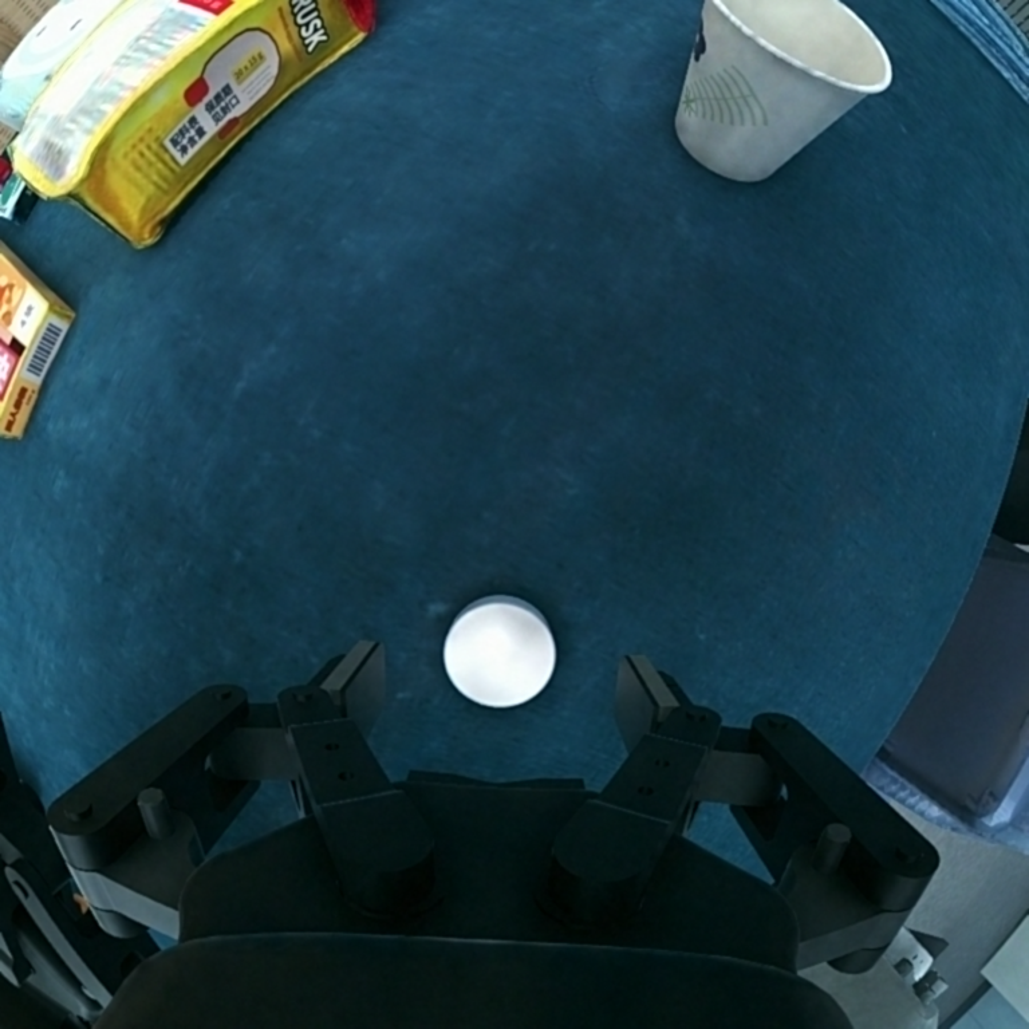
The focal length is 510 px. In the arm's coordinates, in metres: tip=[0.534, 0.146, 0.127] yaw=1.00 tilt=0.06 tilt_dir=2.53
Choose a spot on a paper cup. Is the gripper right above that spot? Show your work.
Paper cup: at (752, 123)
Spot straight below the gripper: (502, 651)
Gap right in the image ≈ 0.083 m
Gap up in the image ≈ 0.203 m
Image right, in the arm's axes = (cos(yaw), sin(yaw)) = (cos(1.00), sin(1.00)) = (0.540, 0.841)
Image up, in the arm's axes = (-sin(yaw), cos(yaw)) = (-0.841, 0.540)
Move = gap right × image right + gap up × image up = 0.083 × (0.540, 0.841) + 0.203 × (-0.841, 0.540) = (-0.126, 0.179) m
New position = tip + move = (0.534, 0.146) + (-0.126, 0.179) = (0.408, 0.325) m
Distance to move = √((-0.126)² + 0.179²) = 0.219 m
Lined up (within 0.02 m)? 0.219 ≥ 0.02, so no
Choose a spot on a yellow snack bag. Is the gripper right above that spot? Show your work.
Yellow snack bag: at (202, 89)
Spot straight below the gripper: (502, 651)
Gap right in the image ≈ -0.139 m
Gap up in the image ≈ 0.222 m
Image right, in the arm's axes = (cos(yaw), sin(yaw)) = (cos(1.00), sin(1.00)) = (0.540, 0.841)
Image up, in the arm's axes = (-sin(yaw), cos(yaw)) = (-0.841, 0.540)
Move = gap right × image right + gap up × image up = -0.139 × (0.540, 0.841) + 0.222 × (-0.841, 0.540) = (-0.262, 0.003) m
New position = tip + move = (0.534, 0.146) + (-0.262, 0.003) = (0.272, 0.149) m
Distance to move = √((-0.262)² + 0.003²) = 0.262 m
Lined up (within 0.02 m)? 0.262 ≥ 0.02, so no
